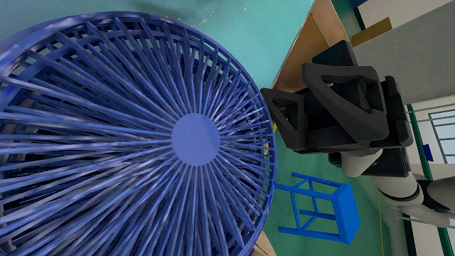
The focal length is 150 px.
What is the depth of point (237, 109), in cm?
10.6
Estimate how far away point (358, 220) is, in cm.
102.1
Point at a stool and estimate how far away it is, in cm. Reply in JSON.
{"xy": [352, 220], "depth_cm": 95.6}
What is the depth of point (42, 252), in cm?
4.6
